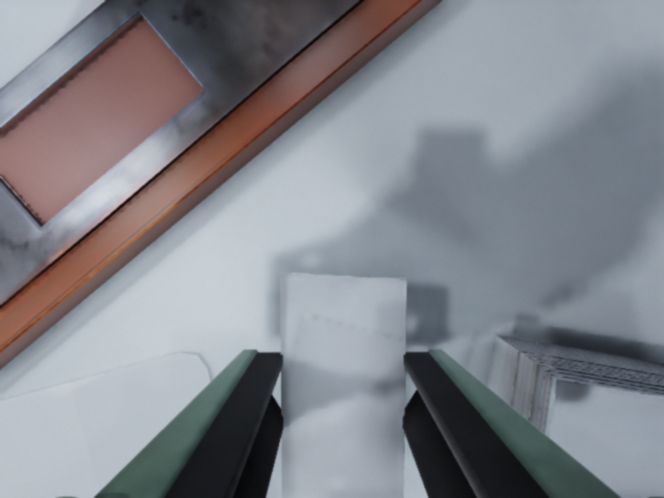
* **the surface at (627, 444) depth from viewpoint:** 0.09 metres
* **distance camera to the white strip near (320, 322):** 0.08 metres
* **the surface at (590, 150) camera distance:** 0.12 metres
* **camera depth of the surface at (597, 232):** 0.12 metres
